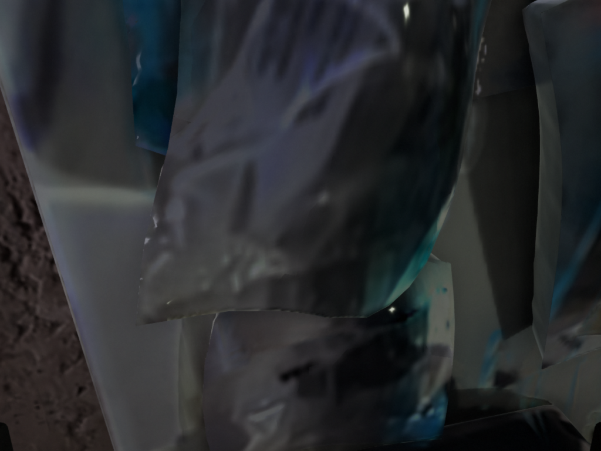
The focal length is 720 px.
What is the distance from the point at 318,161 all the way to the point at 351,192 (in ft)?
0.05

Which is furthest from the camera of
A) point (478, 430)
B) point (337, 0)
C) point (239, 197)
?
point (478, 430)

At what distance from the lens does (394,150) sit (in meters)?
0.18

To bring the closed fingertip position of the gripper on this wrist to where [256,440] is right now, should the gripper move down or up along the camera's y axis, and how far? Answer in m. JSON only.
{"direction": "down", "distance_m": 0.050}

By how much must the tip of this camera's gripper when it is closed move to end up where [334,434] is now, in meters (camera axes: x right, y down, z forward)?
(0.014, 0.049, 0.179)

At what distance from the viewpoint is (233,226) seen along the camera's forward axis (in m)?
0.20

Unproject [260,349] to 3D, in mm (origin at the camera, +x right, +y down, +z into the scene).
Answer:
(-14, 45, 261)

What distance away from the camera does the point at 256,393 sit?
0.27 meters

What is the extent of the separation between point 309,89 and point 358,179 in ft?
0.10

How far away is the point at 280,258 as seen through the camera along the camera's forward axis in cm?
20.1

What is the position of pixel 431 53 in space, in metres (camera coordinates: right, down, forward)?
(0.031, -0.040, 0.169)

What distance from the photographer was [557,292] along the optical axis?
0.28 metres

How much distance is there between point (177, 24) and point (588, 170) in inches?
5.52

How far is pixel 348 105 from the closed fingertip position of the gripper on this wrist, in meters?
0.09

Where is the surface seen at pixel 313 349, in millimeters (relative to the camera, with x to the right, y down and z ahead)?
(5, 44, 255)

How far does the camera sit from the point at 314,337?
0.25m

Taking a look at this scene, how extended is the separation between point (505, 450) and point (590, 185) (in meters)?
0.13

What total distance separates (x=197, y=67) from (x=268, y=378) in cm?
12.9

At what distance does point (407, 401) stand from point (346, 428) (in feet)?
0.09

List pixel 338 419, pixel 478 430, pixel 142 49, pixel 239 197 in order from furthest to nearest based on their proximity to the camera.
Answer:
pixel 478 430 → pixel 338 419 → pixel 142 49 → pixel 239 197

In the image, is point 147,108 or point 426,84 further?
point 147,108

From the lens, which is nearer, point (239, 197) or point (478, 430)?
point (239, 197)

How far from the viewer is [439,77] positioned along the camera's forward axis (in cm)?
17.7

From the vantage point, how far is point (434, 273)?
0.25 m

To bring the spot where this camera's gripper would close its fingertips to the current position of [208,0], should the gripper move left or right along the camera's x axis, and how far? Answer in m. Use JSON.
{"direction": "left", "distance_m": 0.022}

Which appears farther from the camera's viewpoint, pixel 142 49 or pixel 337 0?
pixel 142 49

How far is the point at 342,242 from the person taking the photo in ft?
0.66
